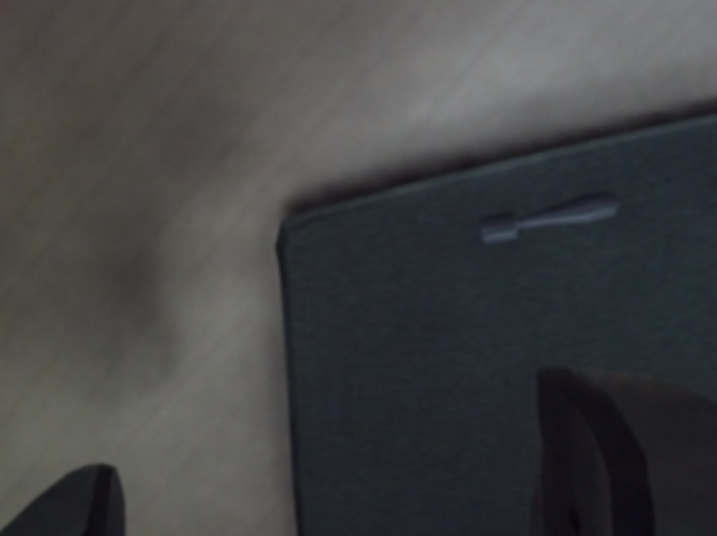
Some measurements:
- What's the approach-axis offset to pixel (646,50) from the fingertips (m)? Tell me briefly.
- About 0.013 m along the axis.
- Estimate the straight-line distance from the gripper tips to pixel (476,22). Answer in m. Tell me briefly.
- Close to 0.058 m.
- Does the direction the gripper faces take it within 0.04 m of pixel (646,50)?
- no
